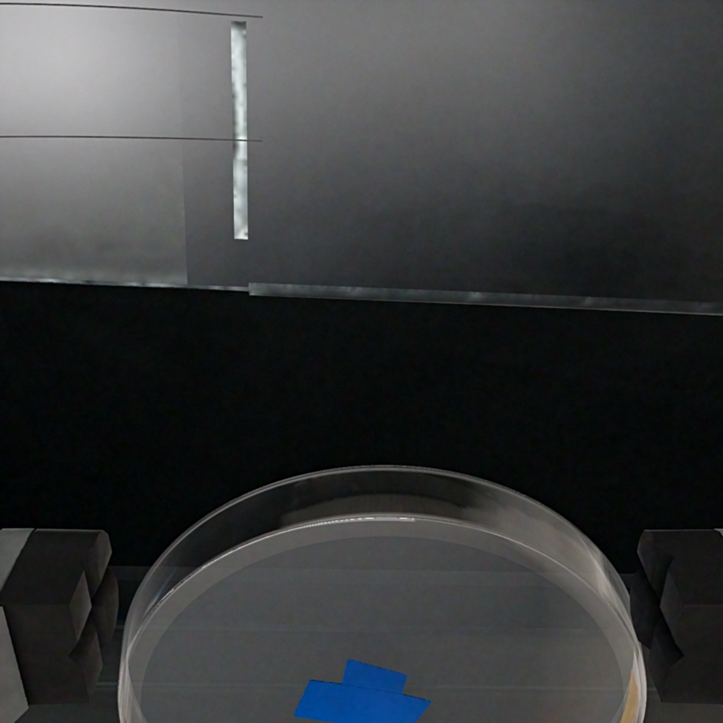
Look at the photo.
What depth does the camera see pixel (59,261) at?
0.125 m
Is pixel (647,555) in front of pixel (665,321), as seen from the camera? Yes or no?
Yes
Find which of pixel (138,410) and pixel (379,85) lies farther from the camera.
Pixel (138,410)
